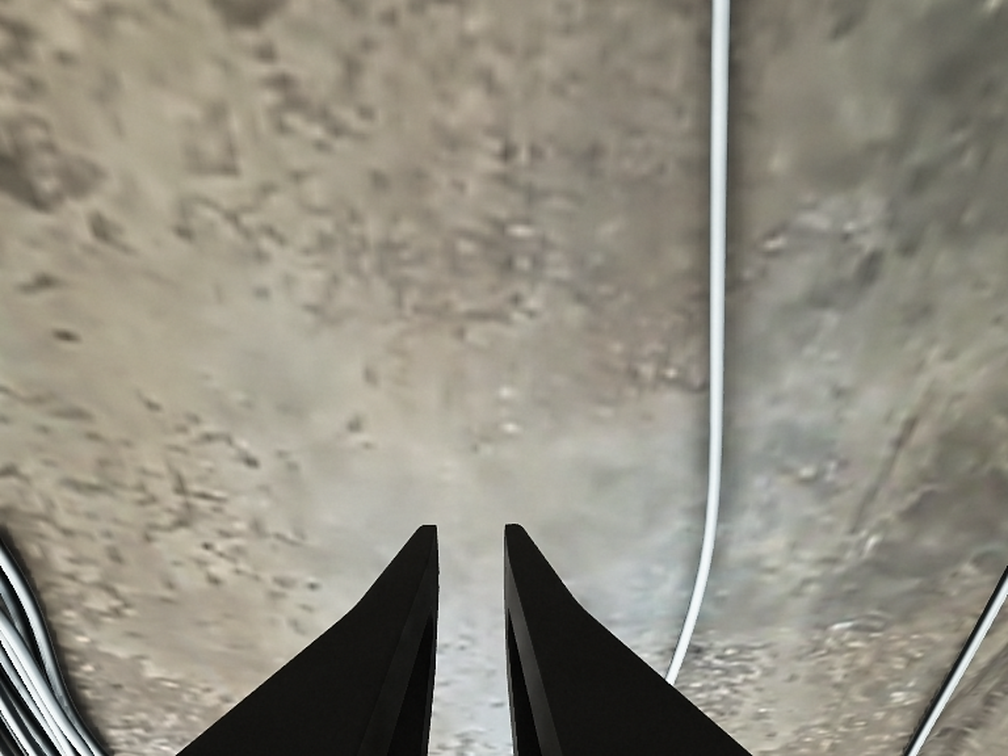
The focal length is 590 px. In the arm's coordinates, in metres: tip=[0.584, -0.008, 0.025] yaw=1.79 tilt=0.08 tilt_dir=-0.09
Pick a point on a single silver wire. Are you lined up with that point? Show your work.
Single silver wire: pixel (715, 435)
Spot straight below the gripper: (477, 412)
Offset right in the picture ≈ 0.062 m
Offset up in the picture ≈ -0.005 m
Picture right, in the arm's axes = (cos(yaw), sin(yaw)) = (cos(1.79), sin(1.79)) = (-0.217, 0.976)
Picture up, in the arm's axes = (-sin(yaw), cos(yaw)) = (-0.976, -0.217)
Move = offset right × picture right + offset up × picture up = 0.062 × (-0.217, 0.976) + (-0.005) × (-0.976, -0.217) = (-0.009, 0.062) m
New position = tip + move = (0.584, -0.008) + (-0.009, 0.062) = (0.575, 0.054) m
Distance to move = √((-0.009)² + 0.062²) = 0.063 m
Lined up (within 0.02 m)? 0.063 ≥ 0.02, so no
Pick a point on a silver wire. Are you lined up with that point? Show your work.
Silver wire: pixel (944, 694)
Spot straight below the gripper: (477, 412)
Offset right in the picture ≈ 0.171 m
Offset up in the picture ≈ -0.122 m
Picture right, in the arm's axes = (cos(yaw), sin(yaw)) = (cos(1.79), sin(1.79)) = (-0.217, 0.976)
Picture up, in the arm's axes = (-sin(yaw), cos(yaw)) = (-0.976, -0.217)
Move = offset right × picture right + offset up × picture up = 0.171 × (-0.217, 0.976) + (-0.122) × (-0.976, -0.217) = (0.082, 0.193) m
New position = tip + move = (0.584, -0.008) + (0.082, 0.193) = (0.666, 0.185) m
Distance to move = √(0.082² + 0.193²) = 0.210 m
Lined up (within 0.02 m)? 0.210 ≥ 0.02, so no
